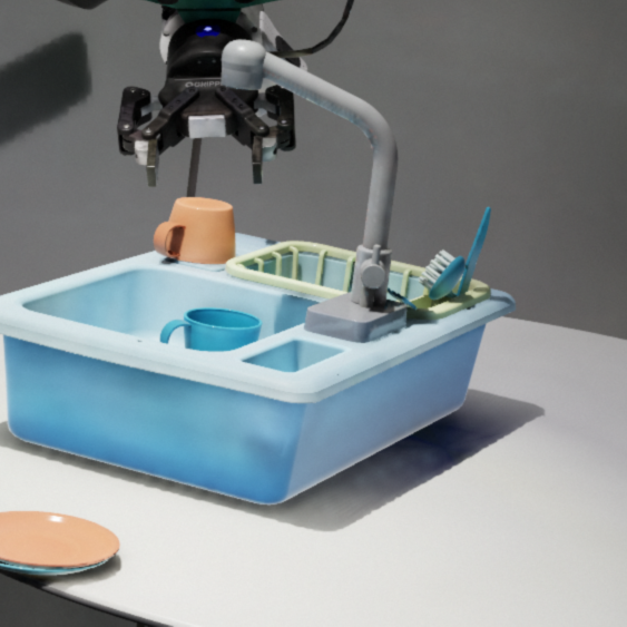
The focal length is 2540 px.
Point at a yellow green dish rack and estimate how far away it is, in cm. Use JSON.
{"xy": [327, 293], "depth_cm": 191.0}
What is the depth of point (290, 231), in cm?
269.8
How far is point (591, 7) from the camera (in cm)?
258.5
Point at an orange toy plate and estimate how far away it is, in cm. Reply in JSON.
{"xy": [30, 537], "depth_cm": 159.5}
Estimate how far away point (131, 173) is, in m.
2.722
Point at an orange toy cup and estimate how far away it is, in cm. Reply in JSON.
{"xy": [202, 236], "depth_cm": 196.5}
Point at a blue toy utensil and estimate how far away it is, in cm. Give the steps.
Position in the image: (444, 265)
Opposite edges: (434, 299), (447, 253)
Apparent size = sqrt((447 - 434)^2 + (299 - 253)^2) = 48 px
True size: about 3.7 cm
Distance from the camera = focal length * true size / apparent size = 2540 * 3.7 / 48 = 195.8 cm
